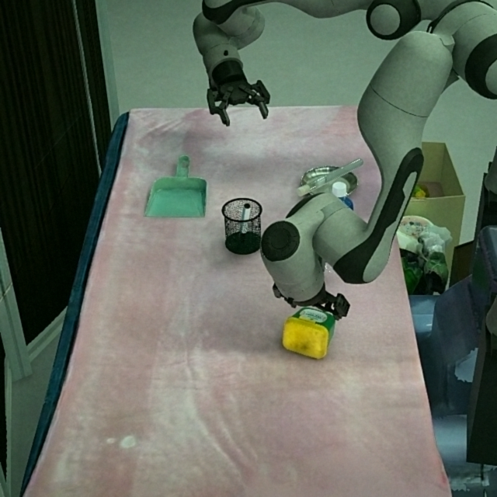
How far does the camera sit from the black pen holder? Answer in a sentence.

The estimated depth of the black pen holder from the camera is 2.18 meters.

What's the overall length of the black pen holder? Answer in a sentence.

Lengthwise, the black pen holder comes in at around 0.13 meters.

Estimate the camera's range to the green dustpan. Answer in a sentence.

From the lens, the green dustpan is about 2.33 meters away.

Between the clear capped tube at column 357, row 161 and the black pen holder at column 255, row 239, what's the distance? Answer in a sentence.

From the clear capped tube at column 357, row 161 to the black pen holder at column 255, row 239 it is 0.37 meters.

